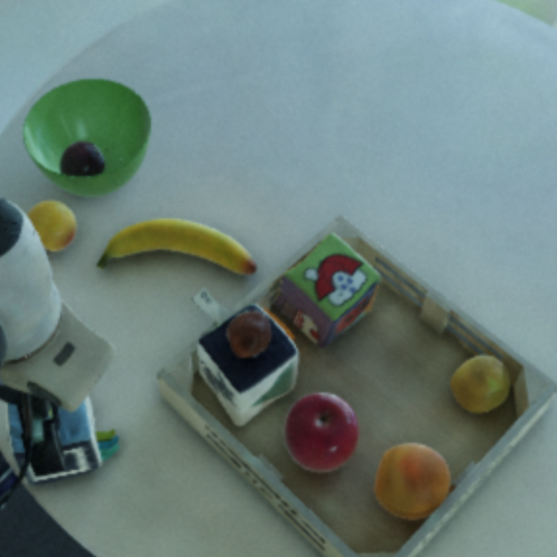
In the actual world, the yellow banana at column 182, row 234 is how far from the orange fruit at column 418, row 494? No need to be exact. Approx. 39 centimetres
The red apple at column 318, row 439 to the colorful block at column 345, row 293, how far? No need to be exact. Approx. 16 centimetres
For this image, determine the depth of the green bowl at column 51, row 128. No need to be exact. Approx. 122 centimetres
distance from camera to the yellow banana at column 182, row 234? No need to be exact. Approx. 115 centimetres
